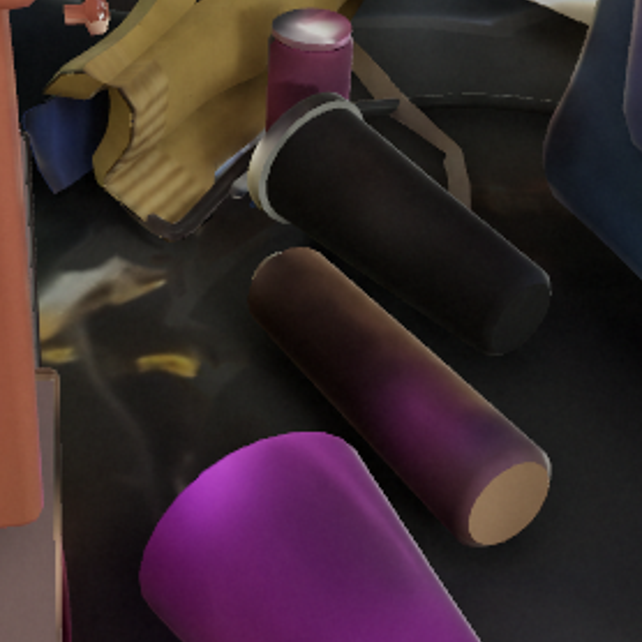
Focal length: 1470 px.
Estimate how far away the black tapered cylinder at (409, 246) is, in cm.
47.5
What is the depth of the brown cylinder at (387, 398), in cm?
38.8
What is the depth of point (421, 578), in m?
0.308
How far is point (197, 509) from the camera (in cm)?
31.2
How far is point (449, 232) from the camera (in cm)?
44.2
